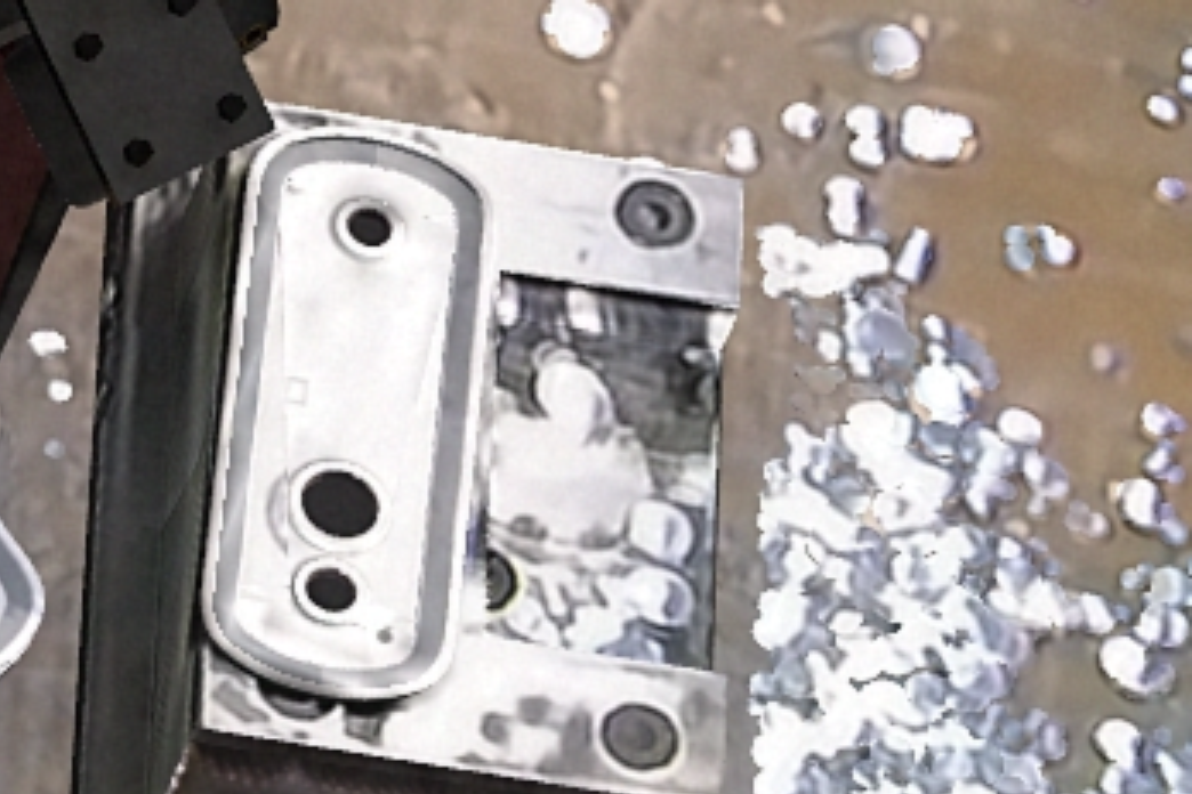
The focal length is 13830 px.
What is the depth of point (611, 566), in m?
2.016
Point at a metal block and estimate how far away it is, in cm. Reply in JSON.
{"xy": [522, 357], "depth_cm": 203.2}
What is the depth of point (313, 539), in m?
1.991
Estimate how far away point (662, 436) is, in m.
2.029
